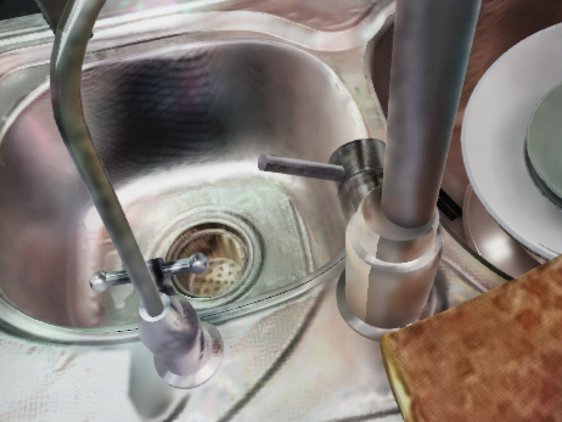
**What's the depth to the small steel filter tap at <180, 331>?
A) 45.3 cm
B) 7.2 cm
C) 24.5 cm
D) 13.3 cm**
C

**What's the depth to point <548, 128>?
A) 4.3 cm
B) 8.9 cm
C) 18.7 cm
D) 39.1 cm**
D

**What's the depth to the metallic faucet valve at <338, 169>?
A) 27.1 cm
B) 15.2 cm**
A

**What's the depth to point <223, 320>?
A) 15.5 cm
B) 30.7 cm**
B

